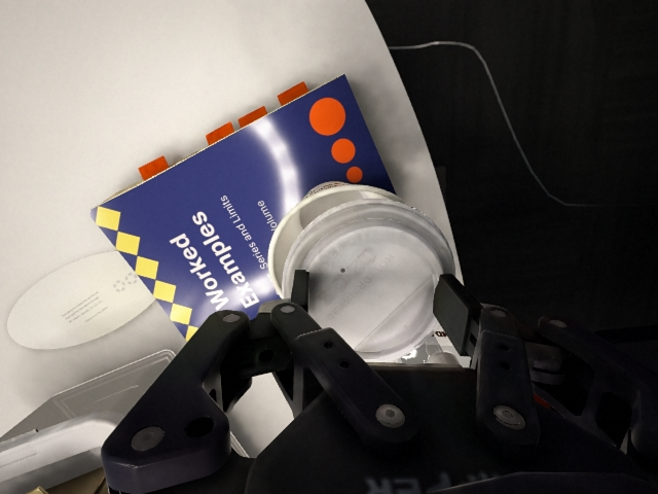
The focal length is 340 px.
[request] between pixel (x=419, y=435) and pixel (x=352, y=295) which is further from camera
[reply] I'd go with pixel (x=352, y=295).
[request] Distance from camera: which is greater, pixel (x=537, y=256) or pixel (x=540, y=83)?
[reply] That's pixel (x=537, y=256).
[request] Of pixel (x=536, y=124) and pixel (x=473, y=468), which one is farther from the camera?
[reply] My answer is pixel (x=536, y=124).
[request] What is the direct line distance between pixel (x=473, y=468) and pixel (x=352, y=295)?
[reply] Approximately 10.0 centimeters.
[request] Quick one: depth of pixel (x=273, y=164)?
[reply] I'd say 28.3 centimeters.
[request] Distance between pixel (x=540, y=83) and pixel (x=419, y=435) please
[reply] 120.4 centimeters or so.
